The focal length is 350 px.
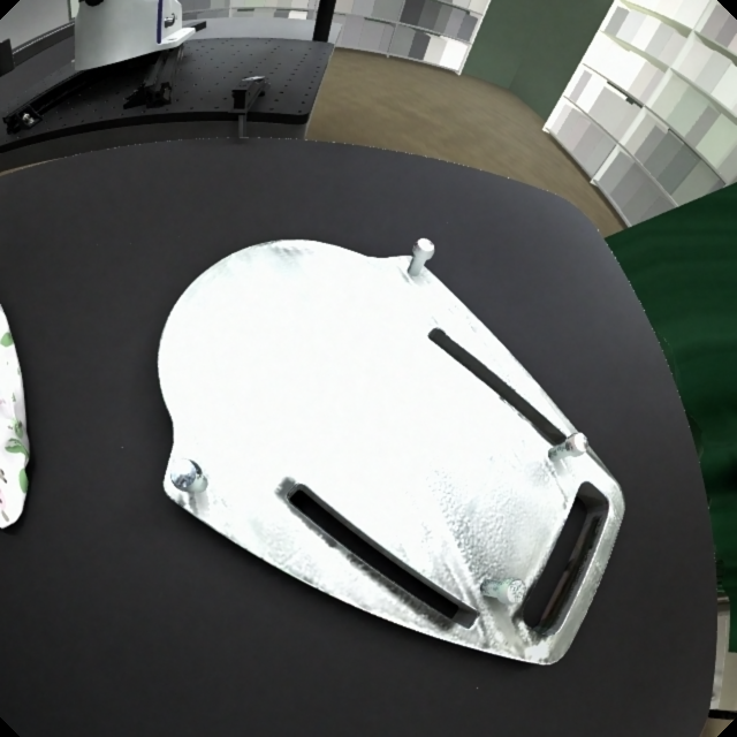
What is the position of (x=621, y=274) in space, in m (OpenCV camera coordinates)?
(0.291, -0.108, 0.319)

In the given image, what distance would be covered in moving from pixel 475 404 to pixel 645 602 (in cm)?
20.8

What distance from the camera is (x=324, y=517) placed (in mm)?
150

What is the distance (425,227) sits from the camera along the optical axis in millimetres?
261

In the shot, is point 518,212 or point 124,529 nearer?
point 124,529

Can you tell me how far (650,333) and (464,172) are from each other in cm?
26.4

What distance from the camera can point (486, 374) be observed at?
0.188 metres

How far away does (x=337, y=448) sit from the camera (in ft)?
0.480

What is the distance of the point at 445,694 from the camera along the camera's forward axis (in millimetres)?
117

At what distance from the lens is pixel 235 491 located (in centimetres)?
12.8

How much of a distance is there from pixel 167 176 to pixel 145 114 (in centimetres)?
12.9

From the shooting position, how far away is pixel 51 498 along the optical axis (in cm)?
11.7

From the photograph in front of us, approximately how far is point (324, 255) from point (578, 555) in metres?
0.231

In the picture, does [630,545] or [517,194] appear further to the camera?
[517,194]

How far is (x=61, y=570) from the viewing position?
0.103m

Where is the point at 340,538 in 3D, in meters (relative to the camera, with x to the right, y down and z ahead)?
(-0.013, 0.078, 0.147)

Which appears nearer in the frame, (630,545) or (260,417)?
(260,417)
